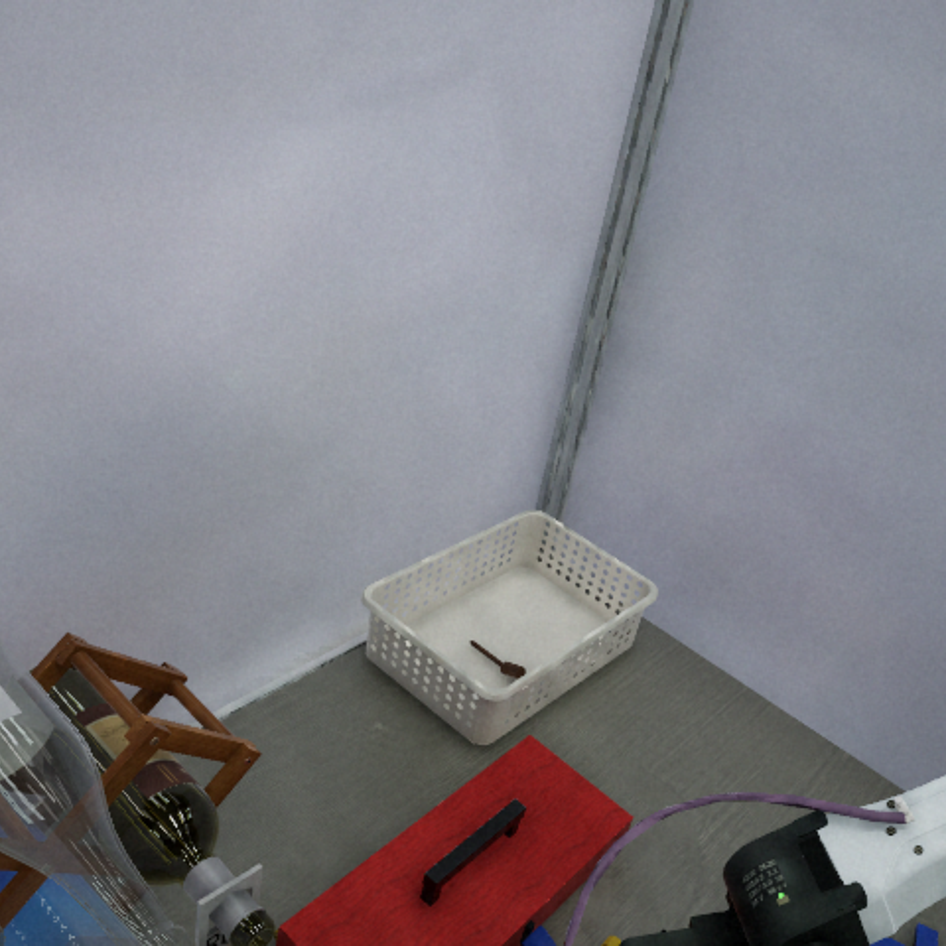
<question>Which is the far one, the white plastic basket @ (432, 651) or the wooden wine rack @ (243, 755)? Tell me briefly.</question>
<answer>Farther: the white plastic basket</answer>
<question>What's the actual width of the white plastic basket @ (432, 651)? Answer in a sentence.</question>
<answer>It's about 21 cm across.</answer>
